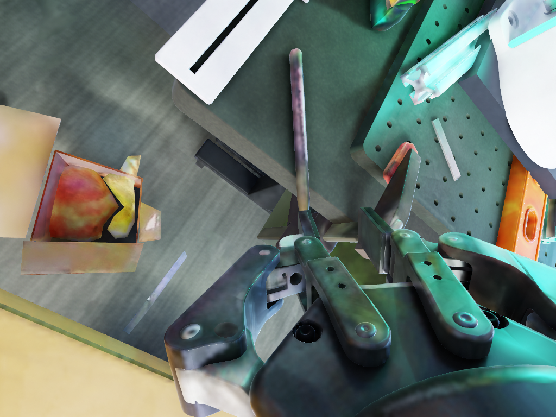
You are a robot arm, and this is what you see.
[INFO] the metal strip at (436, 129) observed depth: 265mm
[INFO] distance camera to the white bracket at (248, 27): 205mm
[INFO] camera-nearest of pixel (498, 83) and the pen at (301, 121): the pen at (301, 121)
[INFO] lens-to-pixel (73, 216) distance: 764mm
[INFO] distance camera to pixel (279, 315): 1091mm
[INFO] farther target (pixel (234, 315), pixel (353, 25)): pixel (353, 25)
